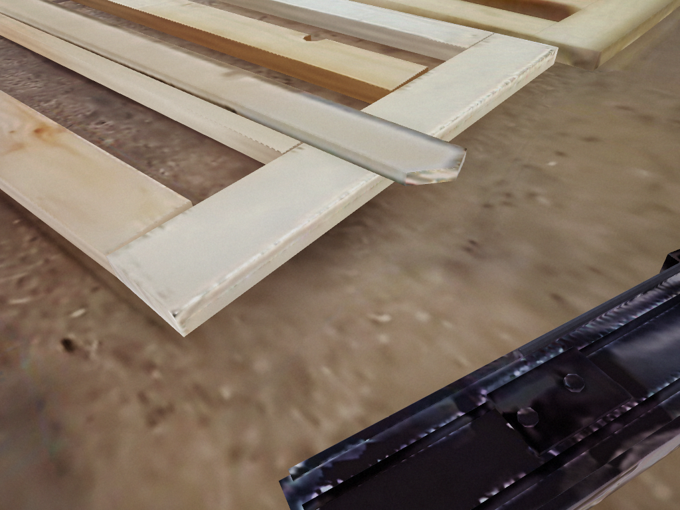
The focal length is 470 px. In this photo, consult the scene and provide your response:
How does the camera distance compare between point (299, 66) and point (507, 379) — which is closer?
point (507, 379)

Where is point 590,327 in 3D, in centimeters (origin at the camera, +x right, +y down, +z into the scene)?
(11.9, 3.4, 22.2)

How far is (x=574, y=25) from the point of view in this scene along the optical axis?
1.995ft

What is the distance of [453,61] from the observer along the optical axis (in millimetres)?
517

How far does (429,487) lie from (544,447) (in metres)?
0.047

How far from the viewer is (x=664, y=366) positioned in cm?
20.3

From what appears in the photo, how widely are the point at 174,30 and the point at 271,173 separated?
1.321ft

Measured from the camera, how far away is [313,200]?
32.4 centimetres

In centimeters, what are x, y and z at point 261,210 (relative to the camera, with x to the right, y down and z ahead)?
(-5.3, -3.0, 31.6)

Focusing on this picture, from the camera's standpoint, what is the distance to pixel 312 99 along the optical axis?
41.7cm

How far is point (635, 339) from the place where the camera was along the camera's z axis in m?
0.215

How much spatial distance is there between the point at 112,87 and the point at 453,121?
0.359 m

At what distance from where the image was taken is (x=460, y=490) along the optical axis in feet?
0.573

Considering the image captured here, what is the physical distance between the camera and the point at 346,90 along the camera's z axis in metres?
0.495

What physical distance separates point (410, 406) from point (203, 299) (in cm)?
12.9

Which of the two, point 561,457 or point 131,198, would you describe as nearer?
point 561,457

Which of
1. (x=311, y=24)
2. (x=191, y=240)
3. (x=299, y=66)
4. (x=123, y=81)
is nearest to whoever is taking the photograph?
(x=191, y=240)

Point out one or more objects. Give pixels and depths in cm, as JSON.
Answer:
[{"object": "light wooden strip", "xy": [128, 50], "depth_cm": 50.3}]
